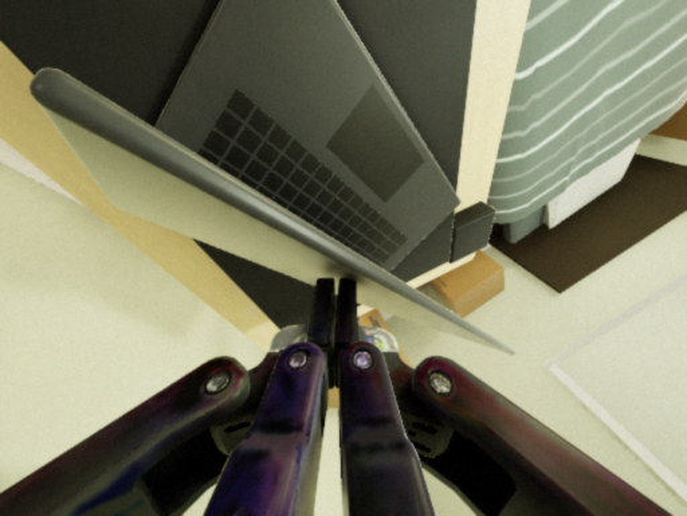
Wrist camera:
Q1. Compare the depth of point [219, 339] and the laptop at [322, 124]. Which is farther?
A1. point [219, 339]

Q2. Compare the depth of point [537, 500] and point [481, 237]. Which is farther?
A2. point [481, 237]

Q3. Compare the depth of point [19, 7] and point [491, 23]. Which is farther?
A3. point [491, 23]

